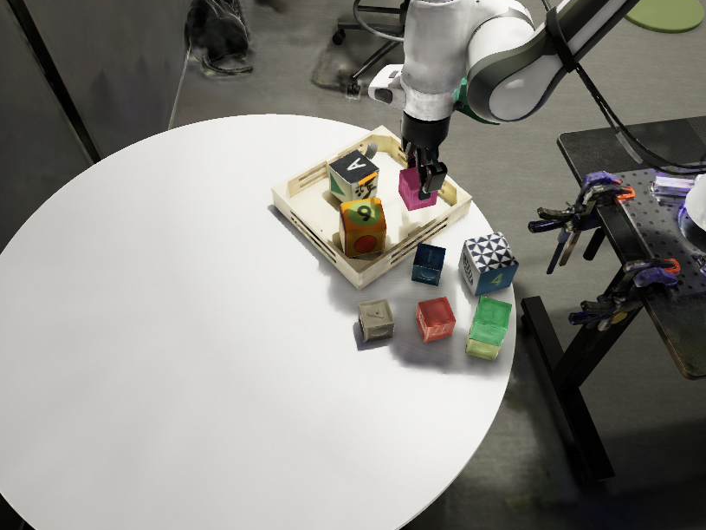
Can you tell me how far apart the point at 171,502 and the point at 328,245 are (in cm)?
50.7

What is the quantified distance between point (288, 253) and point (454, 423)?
0.460m

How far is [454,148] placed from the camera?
93.16 inches

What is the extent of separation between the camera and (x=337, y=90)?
8.494 ft

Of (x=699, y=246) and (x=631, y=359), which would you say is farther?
(x=631, y=359)

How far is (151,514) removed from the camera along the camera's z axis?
0.830 metres

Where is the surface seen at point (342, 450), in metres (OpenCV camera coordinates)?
(-0.016, 0.296, 0.883)

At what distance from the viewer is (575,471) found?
157.6 cm

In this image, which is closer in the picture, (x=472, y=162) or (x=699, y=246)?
(x=699, y=246)

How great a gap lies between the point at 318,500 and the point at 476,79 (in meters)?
0.637

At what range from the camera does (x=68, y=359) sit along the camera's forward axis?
0.983 m

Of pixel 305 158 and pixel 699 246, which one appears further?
pixel 305 158

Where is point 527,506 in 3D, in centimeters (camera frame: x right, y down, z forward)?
(48.9, 67.3, 152.1)

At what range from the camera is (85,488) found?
854 mm

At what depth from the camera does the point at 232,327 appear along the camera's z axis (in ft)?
3.340

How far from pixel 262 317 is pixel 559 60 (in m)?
0.648

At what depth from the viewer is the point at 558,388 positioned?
5.240 ft
